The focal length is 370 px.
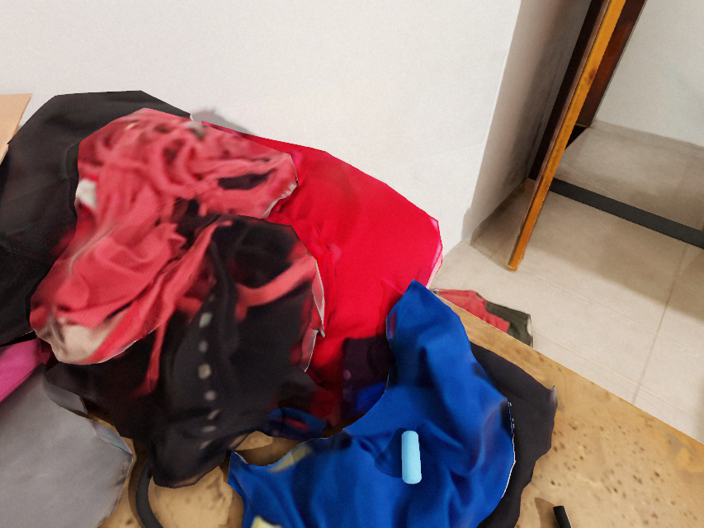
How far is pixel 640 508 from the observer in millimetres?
208

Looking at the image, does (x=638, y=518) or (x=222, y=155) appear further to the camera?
(x=222, y=155)

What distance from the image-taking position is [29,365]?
24.0cm

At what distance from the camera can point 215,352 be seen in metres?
0.203

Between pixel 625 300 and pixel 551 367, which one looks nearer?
pixel 551 367

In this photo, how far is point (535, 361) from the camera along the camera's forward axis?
0.921 ft

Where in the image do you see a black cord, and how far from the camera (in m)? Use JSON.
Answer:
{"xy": [147, 515], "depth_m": 0.215}

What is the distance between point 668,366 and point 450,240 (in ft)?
2.750

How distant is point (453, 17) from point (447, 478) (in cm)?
91.8

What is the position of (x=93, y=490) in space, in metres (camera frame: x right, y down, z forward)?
(-0.145, 0.128, 0.218)

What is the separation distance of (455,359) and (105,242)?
21.8 cm

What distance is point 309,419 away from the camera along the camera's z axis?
249 millimetres

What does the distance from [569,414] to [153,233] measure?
0.304 m

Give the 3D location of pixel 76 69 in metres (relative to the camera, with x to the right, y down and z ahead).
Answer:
(-0.279, -0.198, 0.393)

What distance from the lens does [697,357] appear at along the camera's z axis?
1135mm

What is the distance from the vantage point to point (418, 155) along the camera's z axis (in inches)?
38.27

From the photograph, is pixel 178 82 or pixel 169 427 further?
pixel 178 82

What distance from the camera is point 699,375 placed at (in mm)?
1089

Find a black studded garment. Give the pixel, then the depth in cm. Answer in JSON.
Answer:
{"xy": [188, 422], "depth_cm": 20.7}
